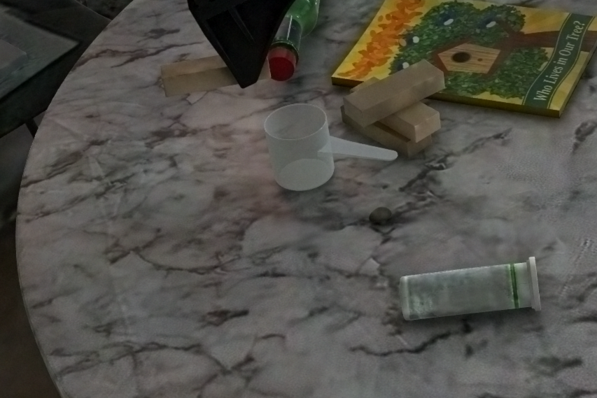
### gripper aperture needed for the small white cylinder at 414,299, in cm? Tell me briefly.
I'd estimate 2.8 centimeters.

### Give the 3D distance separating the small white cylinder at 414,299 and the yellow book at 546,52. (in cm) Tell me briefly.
They're about 31.4 centimeters apart.

